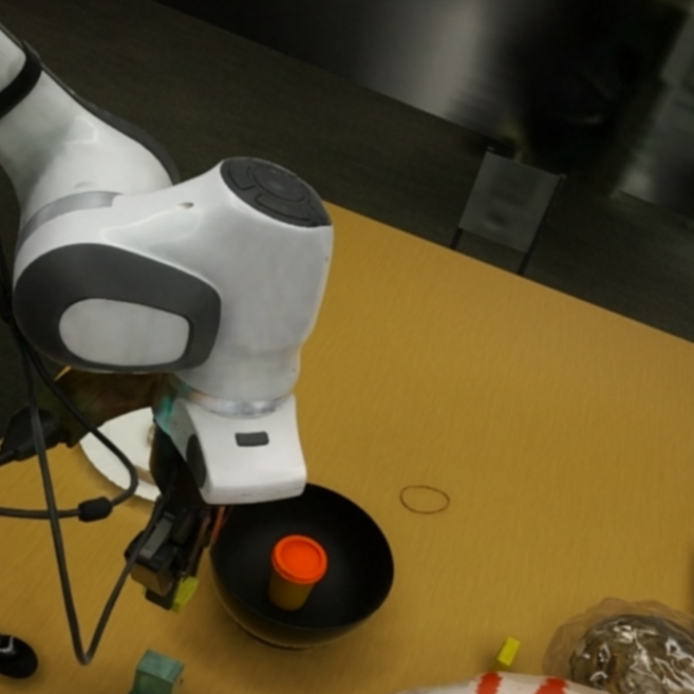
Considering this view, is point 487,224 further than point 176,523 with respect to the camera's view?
Yes

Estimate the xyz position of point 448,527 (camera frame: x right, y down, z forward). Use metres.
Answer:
(0.108, 0.193, 1.084)

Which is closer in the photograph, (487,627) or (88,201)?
(88,201)

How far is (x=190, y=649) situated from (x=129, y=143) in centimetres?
46.0

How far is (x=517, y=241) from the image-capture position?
1.76 meters

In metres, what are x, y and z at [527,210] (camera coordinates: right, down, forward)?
(0.309, -0.233, 1.725)

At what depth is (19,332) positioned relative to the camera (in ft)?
2.14

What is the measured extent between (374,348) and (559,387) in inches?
10.07

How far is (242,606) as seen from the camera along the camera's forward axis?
856 mm

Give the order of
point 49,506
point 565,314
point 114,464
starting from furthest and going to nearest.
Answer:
point 565,314
point 114,464
point 49,506

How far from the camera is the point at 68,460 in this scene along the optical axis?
1.02m

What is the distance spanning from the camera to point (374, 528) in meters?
0.97

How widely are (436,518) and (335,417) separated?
173 mm

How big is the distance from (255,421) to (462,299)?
0.85 meters

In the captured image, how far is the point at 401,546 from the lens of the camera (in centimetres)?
104.6

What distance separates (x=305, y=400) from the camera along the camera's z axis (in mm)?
1188

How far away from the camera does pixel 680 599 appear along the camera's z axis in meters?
1.09
